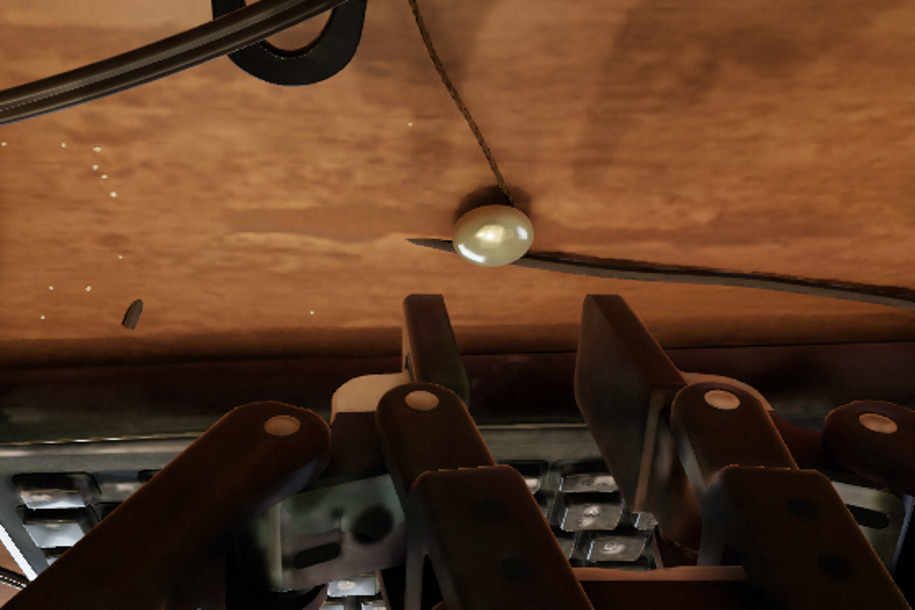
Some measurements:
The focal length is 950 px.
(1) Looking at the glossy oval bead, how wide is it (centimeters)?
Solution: 1.7
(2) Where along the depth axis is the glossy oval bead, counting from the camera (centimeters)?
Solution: 19.4
